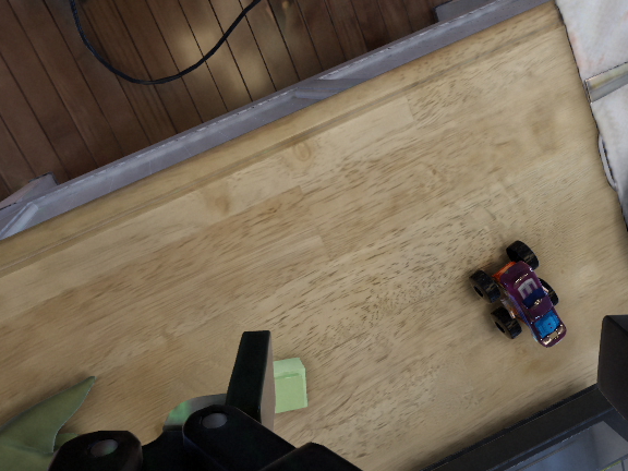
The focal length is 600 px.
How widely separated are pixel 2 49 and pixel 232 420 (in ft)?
4.135

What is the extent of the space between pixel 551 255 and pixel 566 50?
167 mm

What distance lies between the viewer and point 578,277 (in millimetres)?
519

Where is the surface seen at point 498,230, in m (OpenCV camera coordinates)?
(0.151, -0.004, 0.486)

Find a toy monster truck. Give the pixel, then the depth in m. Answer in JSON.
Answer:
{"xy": [519, 303], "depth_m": 0.458}

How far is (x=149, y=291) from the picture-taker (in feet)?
1.391

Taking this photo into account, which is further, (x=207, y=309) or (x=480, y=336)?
(x=480, y=336)

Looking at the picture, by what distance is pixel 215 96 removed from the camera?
1.283 m

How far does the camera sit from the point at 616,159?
1.625ft

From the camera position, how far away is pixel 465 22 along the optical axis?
2.965 feet

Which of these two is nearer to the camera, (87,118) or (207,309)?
(207,309)

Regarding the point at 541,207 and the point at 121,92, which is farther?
the point at 121,92

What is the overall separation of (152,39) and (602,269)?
1.004m

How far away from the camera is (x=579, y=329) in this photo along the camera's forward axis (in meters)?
0.533

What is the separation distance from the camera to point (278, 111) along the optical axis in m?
0.794

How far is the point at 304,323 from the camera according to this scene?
0.460m

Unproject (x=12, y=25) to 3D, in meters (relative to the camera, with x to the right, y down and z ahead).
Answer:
(-0.564, -0.394, 1.161)

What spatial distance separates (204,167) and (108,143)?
3.001 feet
